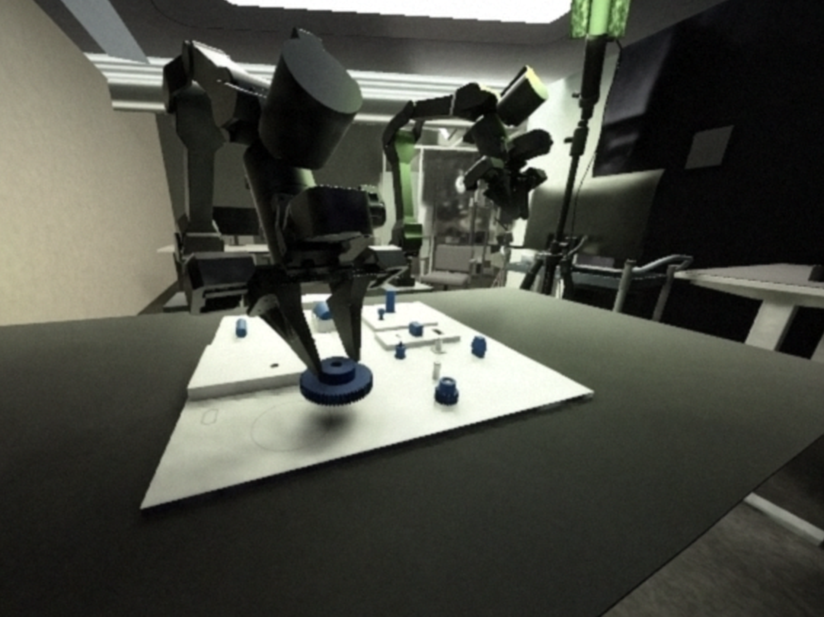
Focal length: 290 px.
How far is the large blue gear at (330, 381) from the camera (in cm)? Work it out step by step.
True size ≈ 6.0 cm
Opposite edges: (300, 381), (372, 381)
Apparent size = 372 − 300 = 72 px
Distance from the camera = focal length × true size ÷ apparent size = 290 × 6.0 ÷ 72 = 24.2 cm
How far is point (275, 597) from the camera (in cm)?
13.4
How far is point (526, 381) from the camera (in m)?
0.316
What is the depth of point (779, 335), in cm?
103.1
